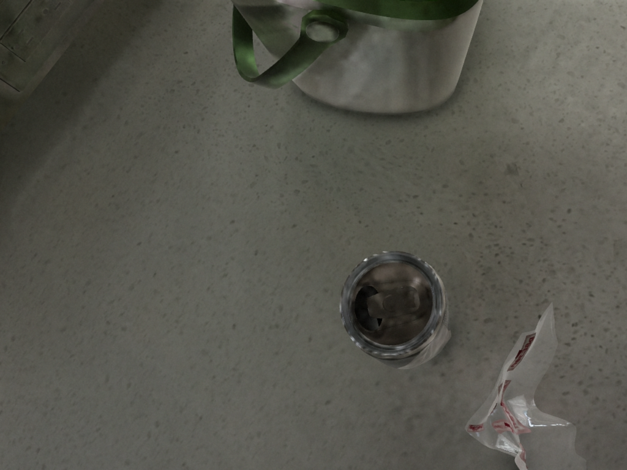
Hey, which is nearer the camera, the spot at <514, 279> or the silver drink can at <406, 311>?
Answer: The silver drink can at <406, 311>
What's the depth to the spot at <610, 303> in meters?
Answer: Roughly 0.447 meters
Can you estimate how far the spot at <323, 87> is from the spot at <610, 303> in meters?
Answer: Roughly 0.258 meters
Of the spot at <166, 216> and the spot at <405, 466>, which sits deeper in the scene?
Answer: The spot at <166, 216>
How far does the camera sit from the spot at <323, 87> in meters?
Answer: Roughly 0.470 meters
